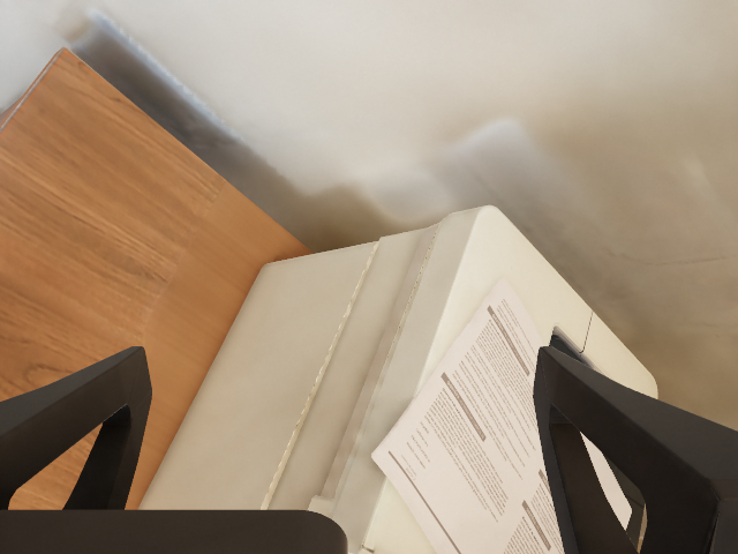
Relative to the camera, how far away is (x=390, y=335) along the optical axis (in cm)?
58.4

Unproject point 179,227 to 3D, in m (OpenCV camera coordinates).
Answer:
(-0.201, -0.052, 0.759)

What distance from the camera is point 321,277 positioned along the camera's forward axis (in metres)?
0.72

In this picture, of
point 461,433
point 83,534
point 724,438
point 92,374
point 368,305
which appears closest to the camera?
point 83,534

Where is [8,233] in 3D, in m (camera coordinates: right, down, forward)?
(-0.322, -0.039, 0.642)

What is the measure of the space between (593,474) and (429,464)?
1.250ft

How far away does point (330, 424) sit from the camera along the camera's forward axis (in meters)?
0.58

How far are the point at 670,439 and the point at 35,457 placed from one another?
97 millimetres

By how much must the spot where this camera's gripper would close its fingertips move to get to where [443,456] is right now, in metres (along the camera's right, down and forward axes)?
(0.061, 0.110, 0.360)

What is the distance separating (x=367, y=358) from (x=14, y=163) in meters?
0.37

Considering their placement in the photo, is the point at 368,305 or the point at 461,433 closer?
the point at 461,433

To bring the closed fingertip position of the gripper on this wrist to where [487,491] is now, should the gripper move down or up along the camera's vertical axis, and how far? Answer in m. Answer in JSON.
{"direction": "down", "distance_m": 0.144}

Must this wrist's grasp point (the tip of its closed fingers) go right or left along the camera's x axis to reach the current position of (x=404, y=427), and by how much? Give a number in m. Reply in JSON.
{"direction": "right", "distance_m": 0.031}

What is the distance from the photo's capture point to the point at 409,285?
60.5 cm

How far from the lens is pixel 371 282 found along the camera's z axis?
26.03 inches

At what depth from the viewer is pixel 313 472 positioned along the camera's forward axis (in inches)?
22.12

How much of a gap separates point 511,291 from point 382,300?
0.368ft

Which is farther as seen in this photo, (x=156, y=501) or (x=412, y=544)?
(x=156, y=501)

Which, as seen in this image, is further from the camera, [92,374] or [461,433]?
[461,433]

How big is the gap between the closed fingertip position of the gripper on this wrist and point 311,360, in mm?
483

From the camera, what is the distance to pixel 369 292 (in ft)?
2.15

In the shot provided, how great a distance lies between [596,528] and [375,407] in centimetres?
40.5

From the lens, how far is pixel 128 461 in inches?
6.01

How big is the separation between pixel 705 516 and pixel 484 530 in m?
0.49

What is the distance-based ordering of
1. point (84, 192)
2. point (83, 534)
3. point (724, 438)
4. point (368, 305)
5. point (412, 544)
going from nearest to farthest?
point (83, 534), point (724, 438), point (412, 544), point (368, 305), point (84, 192)

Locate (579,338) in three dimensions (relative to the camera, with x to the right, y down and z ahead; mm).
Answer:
(198, 58, 676)

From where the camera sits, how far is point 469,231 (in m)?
0.58
